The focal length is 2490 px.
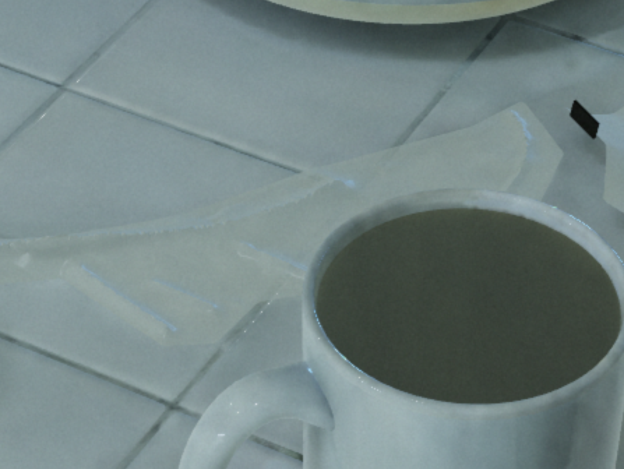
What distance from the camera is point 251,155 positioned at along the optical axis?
812mm

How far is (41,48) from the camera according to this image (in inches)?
33.65

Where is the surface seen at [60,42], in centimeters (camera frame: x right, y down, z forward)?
(-8.6, -6.6, 85.7)

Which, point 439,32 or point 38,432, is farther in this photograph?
point 439,32

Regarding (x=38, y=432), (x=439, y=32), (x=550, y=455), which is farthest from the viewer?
(x=439, y=32)

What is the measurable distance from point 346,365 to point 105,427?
0.144 meters

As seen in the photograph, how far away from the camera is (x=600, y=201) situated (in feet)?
2.609

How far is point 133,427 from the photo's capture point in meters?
0.717

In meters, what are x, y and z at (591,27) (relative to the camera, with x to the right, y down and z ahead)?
(0.097, -0.072, 0.867)

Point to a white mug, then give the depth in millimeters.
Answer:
(464, 427), 584 millimeters

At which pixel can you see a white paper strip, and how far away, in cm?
[173, 292], 75.4 cm

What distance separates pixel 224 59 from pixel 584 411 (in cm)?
29.2

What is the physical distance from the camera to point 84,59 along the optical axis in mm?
851

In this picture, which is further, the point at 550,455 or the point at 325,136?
the point at 325,136

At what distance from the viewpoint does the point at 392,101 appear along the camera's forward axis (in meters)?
0.834

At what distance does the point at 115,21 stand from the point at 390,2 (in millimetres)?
105

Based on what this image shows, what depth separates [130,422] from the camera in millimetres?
718

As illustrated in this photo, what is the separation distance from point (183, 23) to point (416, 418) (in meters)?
0.312

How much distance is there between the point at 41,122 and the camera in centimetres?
82.4
